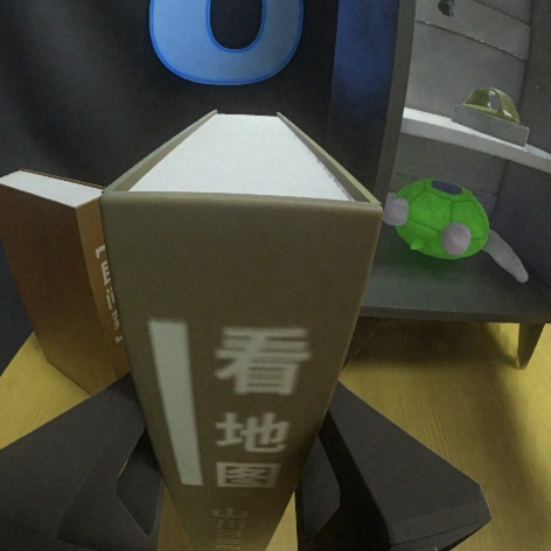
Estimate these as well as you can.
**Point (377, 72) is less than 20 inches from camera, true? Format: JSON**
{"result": true}

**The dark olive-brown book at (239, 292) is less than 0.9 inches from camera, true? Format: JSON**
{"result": false}

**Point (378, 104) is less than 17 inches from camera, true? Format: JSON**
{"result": true}

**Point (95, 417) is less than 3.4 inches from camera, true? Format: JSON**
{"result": true}

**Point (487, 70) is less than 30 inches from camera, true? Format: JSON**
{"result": true}

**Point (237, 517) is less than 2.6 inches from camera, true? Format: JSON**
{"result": false}

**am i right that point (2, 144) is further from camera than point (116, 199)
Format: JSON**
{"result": true}

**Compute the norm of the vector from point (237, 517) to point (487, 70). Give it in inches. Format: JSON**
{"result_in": 28.1}

